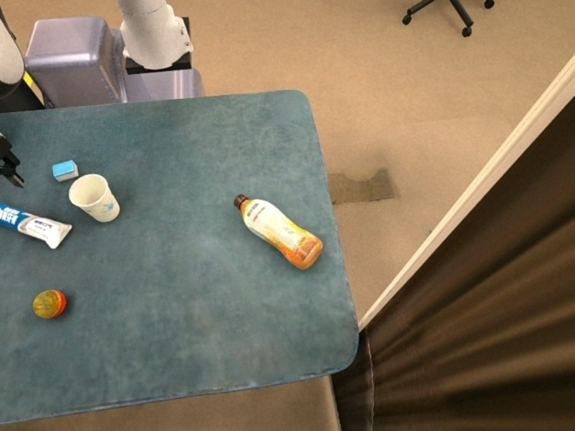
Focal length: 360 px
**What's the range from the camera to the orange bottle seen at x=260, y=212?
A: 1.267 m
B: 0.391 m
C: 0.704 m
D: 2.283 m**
C: 0.704 m

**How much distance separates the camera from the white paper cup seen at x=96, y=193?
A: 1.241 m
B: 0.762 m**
B: 0.762 m

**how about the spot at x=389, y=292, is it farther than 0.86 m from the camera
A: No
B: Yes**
A: No

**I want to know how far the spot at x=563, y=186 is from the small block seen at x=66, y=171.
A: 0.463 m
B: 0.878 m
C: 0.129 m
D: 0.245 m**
B: 0.878 m

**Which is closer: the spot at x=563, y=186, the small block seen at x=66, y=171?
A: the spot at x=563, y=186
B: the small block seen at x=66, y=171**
A: the spot at x=563, y=186

